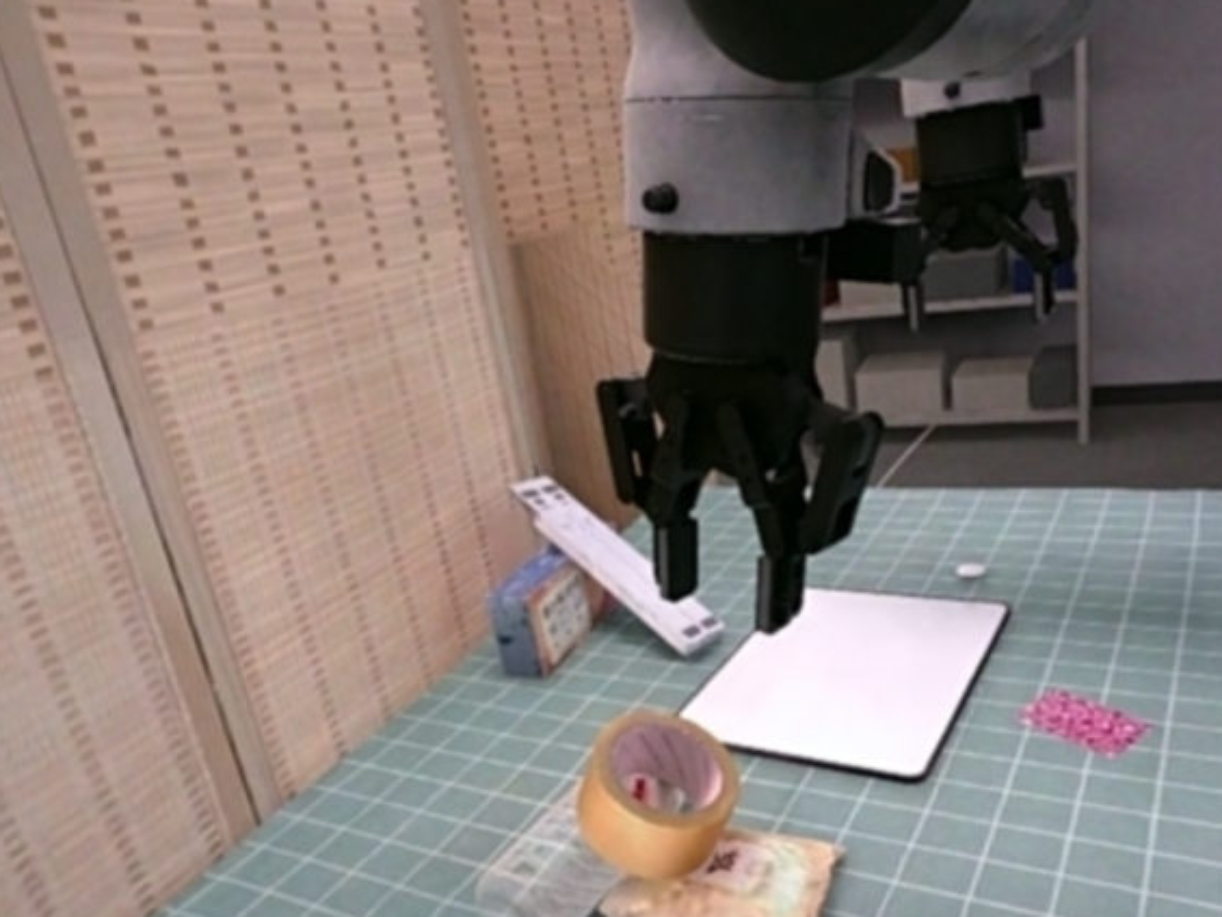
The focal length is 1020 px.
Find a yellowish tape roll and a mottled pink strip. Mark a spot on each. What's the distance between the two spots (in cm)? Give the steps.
Yellowish tape roll: at (628, 838), depth ≈ 62.5 cm
Mottled pink strip: at (1073, 721), depth ≈ 79.4 cm
Offset across the image ≈ 34.5 cm
Depth offset = 79.4 − 62.5 = 16.9 cm
Distance = √(offset across the image² + depth offset²) = √(34.5² + 16.9²) = 38.4 cm
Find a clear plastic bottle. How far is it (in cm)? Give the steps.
Pixel: (563, 866)
Edge pixels: (517, 839), (590, 912)
Size in pixels = √((590 − 517)² + (912 − 839)²) = 103 px
True size ≈ 6.5 cm
Distance from the camera = focal length × true size / size in pixels = 1020 × 6.5 / 103 = 64.4 cm
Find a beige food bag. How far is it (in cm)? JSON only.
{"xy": [771, 911], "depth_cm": 61.9}
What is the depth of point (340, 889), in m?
0.738
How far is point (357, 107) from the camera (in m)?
0.943
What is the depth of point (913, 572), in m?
1.095
